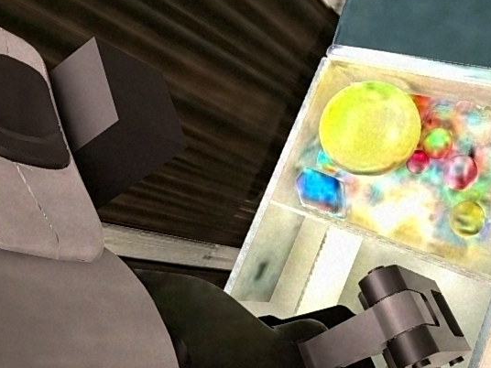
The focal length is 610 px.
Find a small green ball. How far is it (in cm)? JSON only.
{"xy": [440, 142], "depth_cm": 29.8}
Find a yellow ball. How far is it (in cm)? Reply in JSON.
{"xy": [357, 140], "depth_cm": 27.7}
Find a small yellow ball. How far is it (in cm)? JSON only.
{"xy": [467, 225], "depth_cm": 28.0}
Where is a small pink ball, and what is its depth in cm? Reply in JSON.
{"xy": [464, 172], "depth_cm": 28.7}
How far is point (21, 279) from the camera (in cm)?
9.2
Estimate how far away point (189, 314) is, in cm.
13.3
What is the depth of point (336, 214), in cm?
30.8
